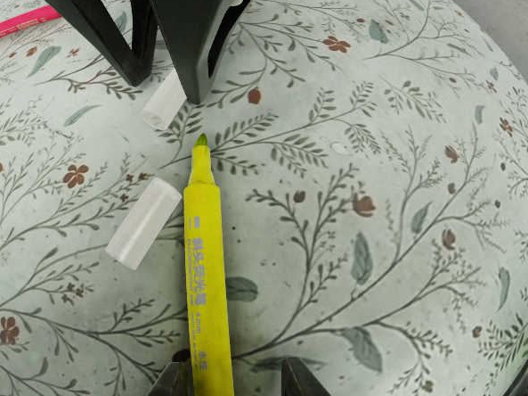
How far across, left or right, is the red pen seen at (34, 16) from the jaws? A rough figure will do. left 17 cm
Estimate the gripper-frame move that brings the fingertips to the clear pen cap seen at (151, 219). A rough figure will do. left 3 cm / up 5 cm / forward 4 cm
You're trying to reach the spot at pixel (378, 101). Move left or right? right
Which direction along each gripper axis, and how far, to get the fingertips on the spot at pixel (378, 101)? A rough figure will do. right 9 cm / up 10 cm / forward 9 cm
